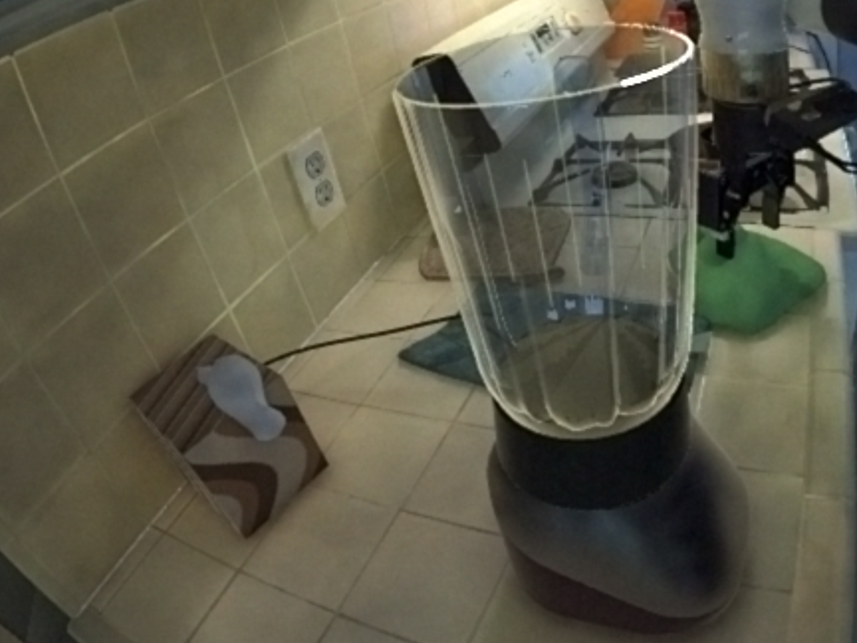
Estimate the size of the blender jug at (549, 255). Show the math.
True size ≈ 26.2 cm
Edge pixels: (543, 28), (556, 505)
Apparent size = √((556 − 543)² + (505 − 28)²) = 477 px
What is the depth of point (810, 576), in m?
0.393
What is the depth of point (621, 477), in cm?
32.9
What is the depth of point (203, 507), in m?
0.565
